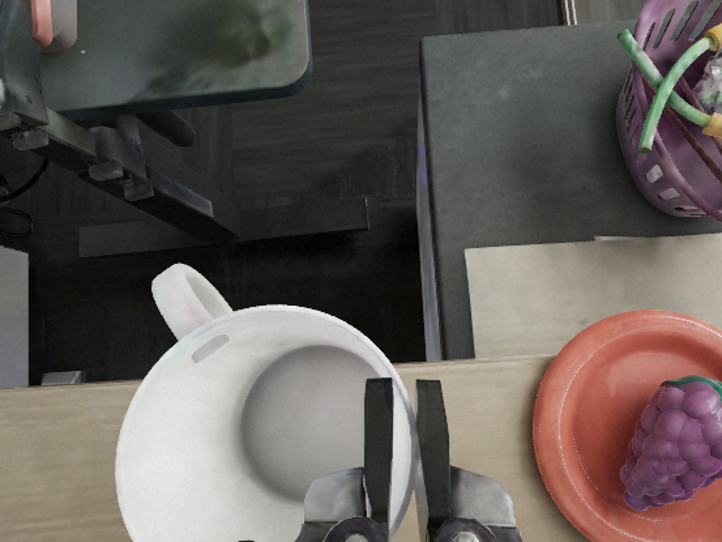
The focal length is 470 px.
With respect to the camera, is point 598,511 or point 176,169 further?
point 176,169

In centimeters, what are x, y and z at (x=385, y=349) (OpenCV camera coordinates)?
(5.6, 17.1, 101.2)

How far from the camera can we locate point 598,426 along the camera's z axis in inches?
9.93

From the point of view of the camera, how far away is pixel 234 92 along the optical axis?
12.37 inches

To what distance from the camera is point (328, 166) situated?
108.8 centimetres

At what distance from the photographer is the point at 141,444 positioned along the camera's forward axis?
0.125 metres

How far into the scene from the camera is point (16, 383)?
3.246ft

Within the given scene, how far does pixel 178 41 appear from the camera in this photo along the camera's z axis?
12.71 inches

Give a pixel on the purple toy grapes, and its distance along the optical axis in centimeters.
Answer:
[701, 447], 20.8 centimeters

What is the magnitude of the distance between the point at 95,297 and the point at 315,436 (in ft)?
3.521

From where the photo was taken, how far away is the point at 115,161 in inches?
14.16

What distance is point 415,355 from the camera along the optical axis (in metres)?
1.004

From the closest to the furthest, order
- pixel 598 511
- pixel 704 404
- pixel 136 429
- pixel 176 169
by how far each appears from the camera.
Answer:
pixel 136 429
pixel 704 404
pixel 598 511
pixel 176 169

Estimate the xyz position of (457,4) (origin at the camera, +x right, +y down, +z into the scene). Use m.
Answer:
(0.234, -0.636, 1.119)

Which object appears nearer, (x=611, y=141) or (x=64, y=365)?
(x=611, y=141)

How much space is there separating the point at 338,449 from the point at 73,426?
187 millimetres

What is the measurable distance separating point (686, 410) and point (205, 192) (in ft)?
2.553

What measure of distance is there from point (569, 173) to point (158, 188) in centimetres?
38.6
